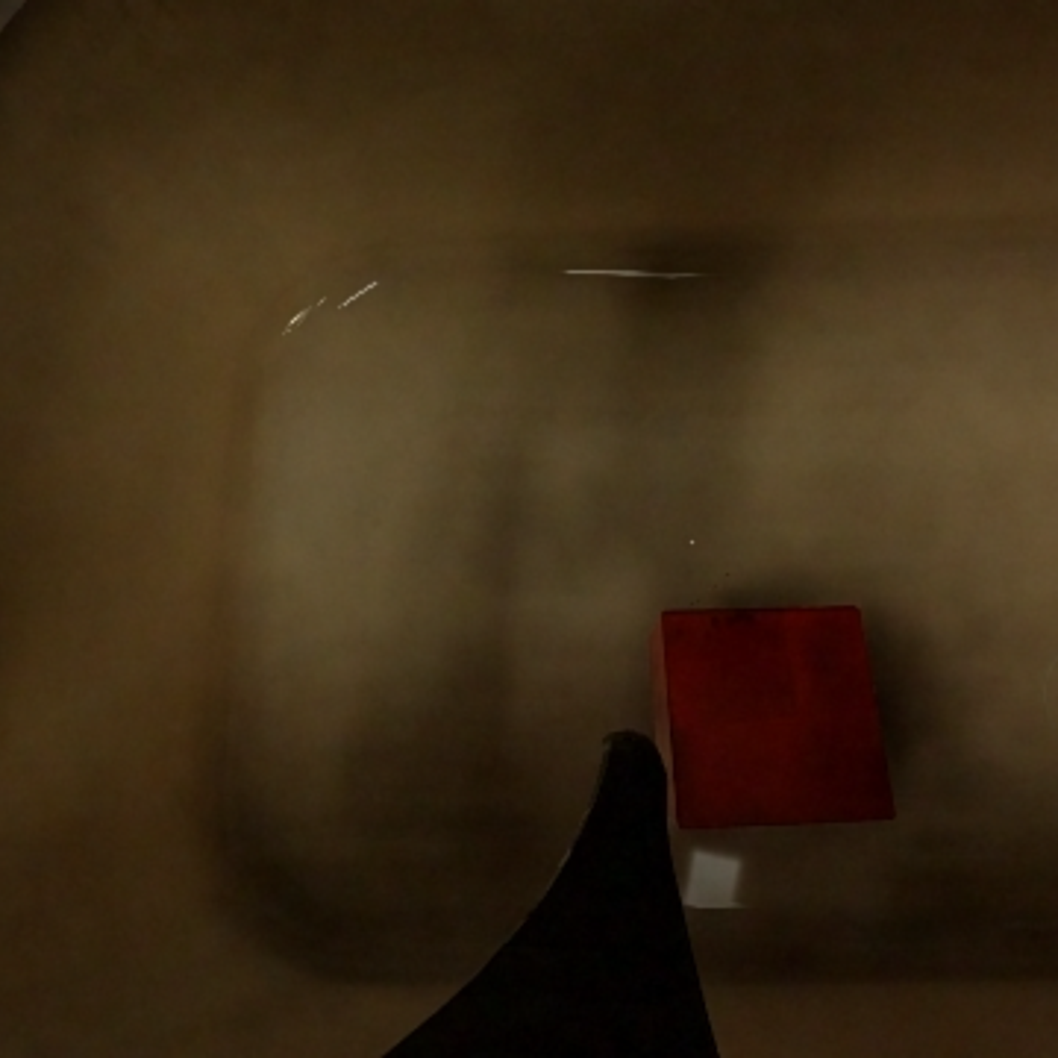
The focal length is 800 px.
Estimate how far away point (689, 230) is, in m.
0.261
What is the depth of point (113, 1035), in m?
0.154
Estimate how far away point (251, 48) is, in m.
0.191
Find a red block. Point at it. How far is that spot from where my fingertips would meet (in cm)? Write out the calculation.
Where the fingertips would meet: at (878, 779), depth ≈ 11.6 cm
Red block: at (742, 697), depth ≈ 18.7 cm
Forward = object depth - fingertip depth = 18.7 - 11.6 = 7.1 cm
Right of the fingertips ≈ -0.4 cm
Down from the fingertips ≈ 0.3 cm
Straight-line distance = √(forward² + right² + down²) = √(7.1² + (-0.4)² + 0.3²) = 7.1 cm
